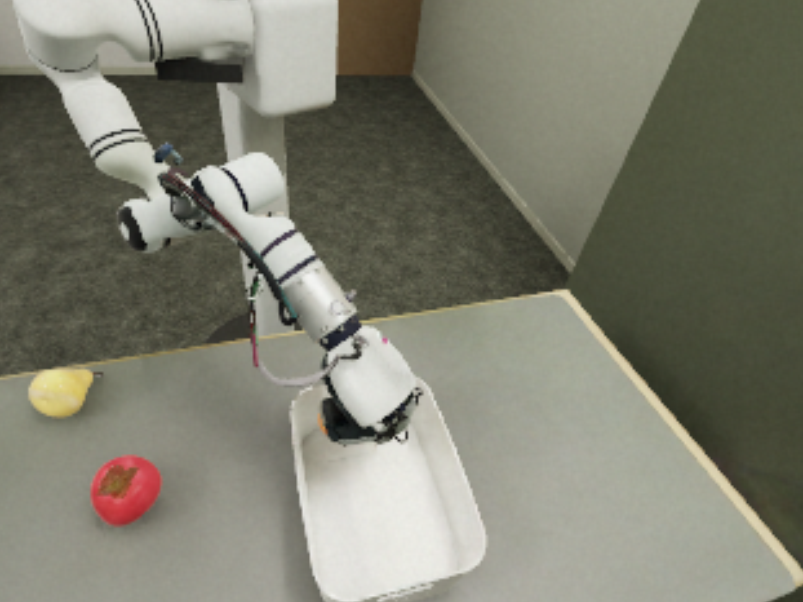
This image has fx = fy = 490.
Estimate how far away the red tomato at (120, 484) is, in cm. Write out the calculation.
Physical size ~ 7.7 cm
Edge pixels: (103, 467), (147, 511)
Size in pixels = sqrt((147 - 103)**2 + (511 - 467)**2) = 62 px
Distance from the camera = focal length * physical size / size in pixels = 490 * 7.7 / 62 = 60.9 cm
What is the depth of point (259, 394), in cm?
78.2
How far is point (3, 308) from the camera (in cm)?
187.3
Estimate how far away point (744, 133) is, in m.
0.969
